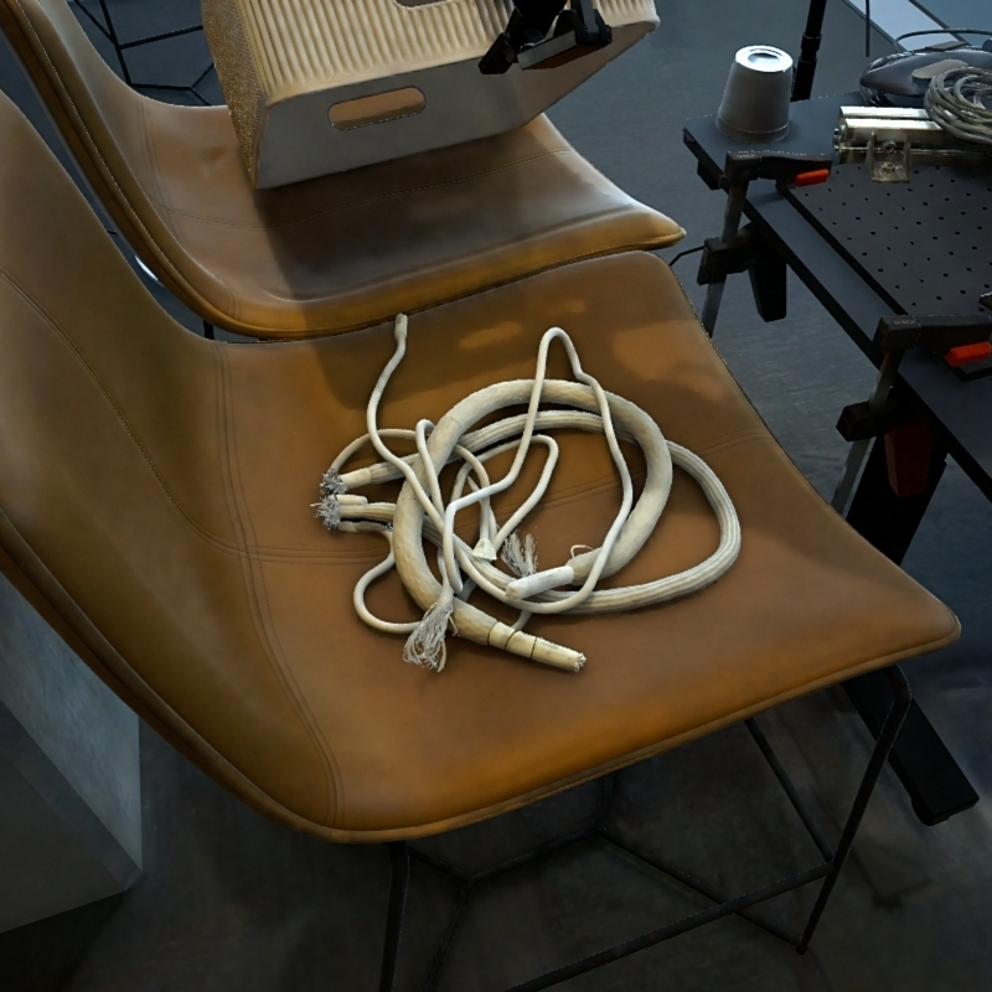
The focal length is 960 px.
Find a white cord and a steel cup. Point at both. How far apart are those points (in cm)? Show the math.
White cord: at (553, 455), depth ≈ 71.9 cm
Steel cup: at (766, 120), depth ≈ 97.8 cm
Gap in the image plane ≈ 40.7 cm
Depth gap = 97.8 − 71.9 = 25.9 cm
Total distance = √(gap in the image plane² + depth gap²) = √(40.7² + 25.9²) = 48.2 cm
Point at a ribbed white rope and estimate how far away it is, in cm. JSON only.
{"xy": [630, 597], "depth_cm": 62.1}
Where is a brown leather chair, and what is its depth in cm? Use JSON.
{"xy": [258, 261], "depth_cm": 86.2}
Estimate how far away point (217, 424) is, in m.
0.67
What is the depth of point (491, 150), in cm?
102.0
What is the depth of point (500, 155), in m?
1.01
